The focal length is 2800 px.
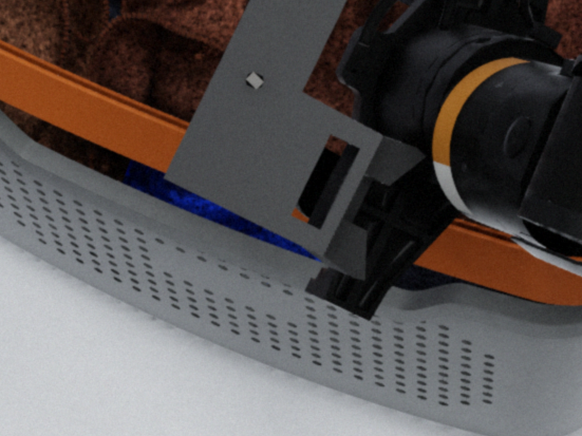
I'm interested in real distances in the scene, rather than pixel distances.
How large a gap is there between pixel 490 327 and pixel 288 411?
18.1 cm

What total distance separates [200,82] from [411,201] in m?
0.301

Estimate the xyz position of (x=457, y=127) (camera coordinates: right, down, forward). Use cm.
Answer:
(5.4, -2.9, 90.8)

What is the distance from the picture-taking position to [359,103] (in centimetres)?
97.5

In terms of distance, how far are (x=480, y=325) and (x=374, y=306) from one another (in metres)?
0.176

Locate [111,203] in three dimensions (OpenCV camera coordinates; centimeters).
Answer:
(-7.5, -0.6, 117.5)

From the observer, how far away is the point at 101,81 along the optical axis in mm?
1269

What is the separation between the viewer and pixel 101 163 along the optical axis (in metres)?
1.321

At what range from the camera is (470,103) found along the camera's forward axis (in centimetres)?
90.7

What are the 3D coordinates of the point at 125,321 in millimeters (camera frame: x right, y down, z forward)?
(-79, 49, 1331)

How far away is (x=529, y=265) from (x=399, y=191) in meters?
0.113

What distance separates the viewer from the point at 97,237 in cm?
125.4

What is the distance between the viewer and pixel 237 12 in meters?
1.241

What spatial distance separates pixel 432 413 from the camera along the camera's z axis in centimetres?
128.4

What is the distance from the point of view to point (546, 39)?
947 mm

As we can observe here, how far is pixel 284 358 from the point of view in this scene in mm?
1289
